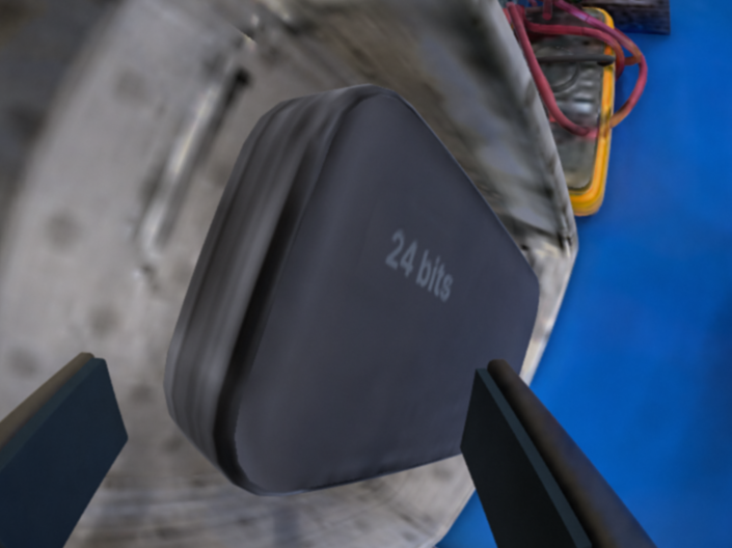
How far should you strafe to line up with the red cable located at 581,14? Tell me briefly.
Looks like 0.185 meters to the right.
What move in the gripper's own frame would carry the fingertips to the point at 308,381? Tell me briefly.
Roughly 0.005 meters to the right, 0.001 meters up and 0.011 meters forward.
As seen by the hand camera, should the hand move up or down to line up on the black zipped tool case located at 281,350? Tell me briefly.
Shift up, then it points at the black zipped tool case located at 281,350.
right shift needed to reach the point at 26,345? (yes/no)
no
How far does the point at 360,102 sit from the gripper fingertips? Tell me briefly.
I'd put it at 0.067 meters.
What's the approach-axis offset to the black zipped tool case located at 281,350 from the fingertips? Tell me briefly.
0.006 meters ahead.
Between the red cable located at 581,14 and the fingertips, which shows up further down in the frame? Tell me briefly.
The fingertips are further down in the frame.
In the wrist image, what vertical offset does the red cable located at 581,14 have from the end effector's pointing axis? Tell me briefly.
0.162 meters up in the tool frame.
